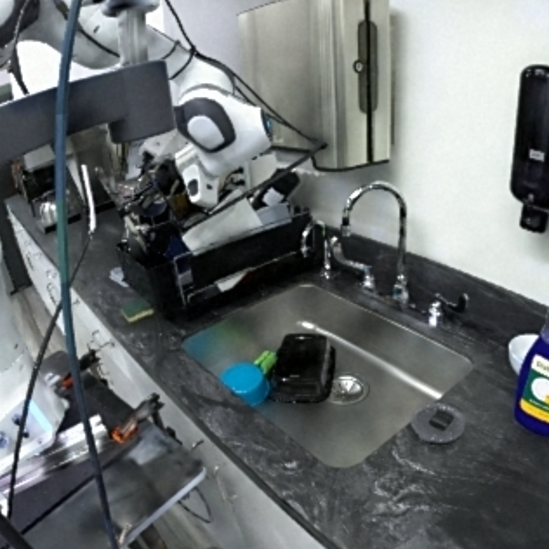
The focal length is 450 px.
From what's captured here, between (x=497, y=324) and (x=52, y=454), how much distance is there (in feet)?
2.956

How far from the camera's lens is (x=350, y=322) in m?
1.101

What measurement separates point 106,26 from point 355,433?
2.802 ft

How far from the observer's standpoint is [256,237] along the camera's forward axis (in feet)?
3.567

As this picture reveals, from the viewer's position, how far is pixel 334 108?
0.819 meters

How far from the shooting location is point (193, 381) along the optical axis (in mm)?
837

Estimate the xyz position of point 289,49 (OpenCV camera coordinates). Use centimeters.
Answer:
(1.6, -46.1, 83.9)

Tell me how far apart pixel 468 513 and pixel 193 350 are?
2.347ft

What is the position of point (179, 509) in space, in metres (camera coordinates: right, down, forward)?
(-0.390, 0.877, 1.520)

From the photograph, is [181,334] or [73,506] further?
[181,334]

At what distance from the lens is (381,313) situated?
3.261 feet

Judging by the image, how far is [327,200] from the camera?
1217 mm

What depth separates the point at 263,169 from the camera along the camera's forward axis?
4.615ft

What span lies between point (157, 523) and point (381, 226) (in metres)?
1.326

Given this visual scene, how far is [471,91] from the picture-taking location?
2.536 ft

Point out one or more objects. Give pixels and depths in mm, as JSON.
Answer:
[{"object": "black drying rack", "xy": [280, 245], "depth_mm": 1140}]

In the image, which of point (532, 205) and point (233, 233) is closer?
point (532, 205)

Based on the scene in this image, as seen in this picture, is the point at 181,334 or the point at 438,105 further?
the point at 181,334
